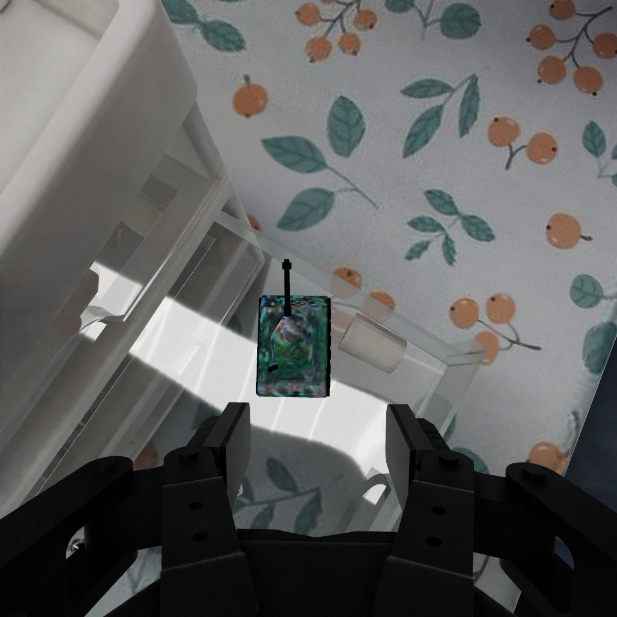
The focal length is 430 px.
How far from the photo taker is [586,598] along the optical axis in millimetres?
80

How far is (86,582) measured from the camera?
9.4cm

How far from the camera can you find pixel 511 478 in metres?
0.100

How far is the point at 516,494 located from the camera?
0.098 metres

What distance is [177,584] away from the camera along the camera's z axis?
0.193 ft

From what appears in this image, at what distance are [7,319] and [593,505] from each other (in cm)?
12.9

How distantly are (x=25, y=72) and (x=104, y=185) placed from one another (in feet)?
0.138

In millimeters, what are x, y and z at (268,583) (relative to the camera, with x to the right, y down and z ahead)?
(-6, 44, 70)

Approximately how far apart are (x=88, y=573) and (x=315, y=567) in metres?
0.057

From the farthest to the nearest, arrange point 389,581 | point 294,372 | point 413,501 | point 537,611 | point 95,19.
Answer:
1. point 537,611
2. point 294,372
3. point 95,19
4. point 413,501
5. point 389,581

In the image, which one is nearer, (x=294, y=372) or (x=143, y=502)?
(x=143, y=502)

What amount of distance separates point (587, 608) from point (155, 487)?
0.092 meters

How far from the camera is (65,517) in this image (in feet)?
0.279

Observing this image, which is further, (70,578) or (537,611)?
(537,611)

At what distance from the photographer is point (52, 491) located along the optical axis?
94 millimetres

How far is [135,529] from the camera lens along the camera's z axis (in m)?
0.103

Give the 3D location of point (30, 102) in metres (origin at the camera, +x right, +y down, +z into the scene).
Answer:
(-0.069, -0.051, 0.108)
